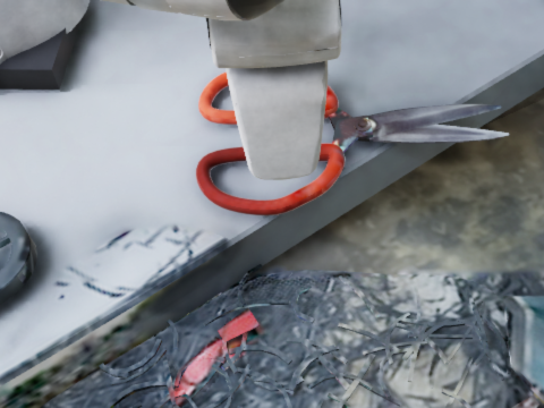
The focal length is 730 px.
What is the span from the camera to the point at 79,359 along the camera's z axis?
18.70 inches

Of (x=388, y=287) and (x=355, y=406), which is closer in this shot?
(x=355, y=406)

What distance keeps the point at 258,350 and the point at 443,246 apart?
0.166 m

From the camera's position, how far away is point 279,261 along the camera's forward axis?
1.792 feet

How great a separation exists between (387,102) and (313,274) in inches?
5.77

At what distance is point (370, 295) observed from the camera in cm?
52.0

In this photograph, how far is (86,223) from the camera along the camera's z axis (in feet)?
1.665

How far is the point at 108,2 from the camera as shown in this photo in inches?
25.41

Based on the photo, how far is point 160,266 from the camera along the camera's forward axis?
1.590 feet

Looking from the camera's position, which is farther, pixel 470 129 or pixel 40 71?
pixel 40 71

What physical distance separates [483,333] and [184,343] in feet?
0.668

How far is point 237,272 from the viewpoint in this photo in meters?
0.525

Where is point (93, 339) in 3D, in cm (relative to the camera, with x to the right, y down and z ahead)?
(-11.5, 8.7, 46.8)

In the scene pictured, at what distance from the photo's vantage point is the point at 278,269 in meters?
0.542

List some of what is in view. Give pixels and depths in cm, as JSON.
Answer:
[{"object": "red handled shears", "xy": [402, 119], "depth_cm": 53.4}]

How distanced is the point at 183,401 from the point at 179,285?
76 millimetres

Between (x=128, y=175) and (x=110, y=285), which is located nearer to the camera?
(x=110, y=285)

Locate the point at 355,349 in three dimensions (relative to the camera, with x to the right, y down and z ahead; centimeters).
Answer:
(5.6, 9.8, 48.9)
